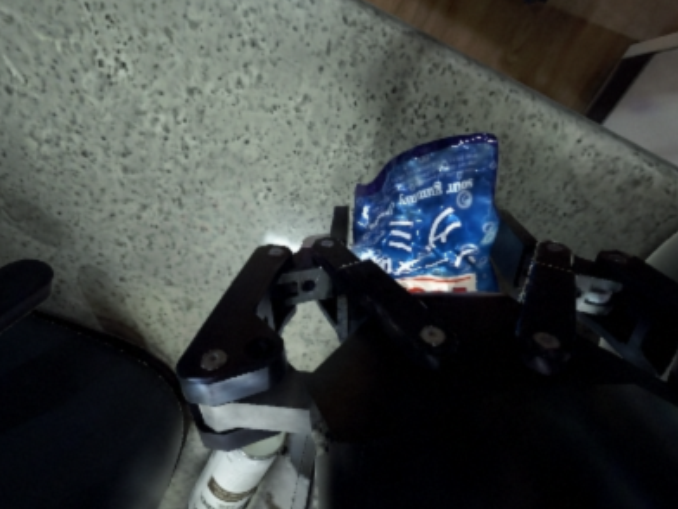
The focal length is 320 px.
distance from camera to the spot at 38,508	0.203 m
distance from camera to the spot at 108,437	0.245 m
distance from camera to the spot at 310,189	0.228 m
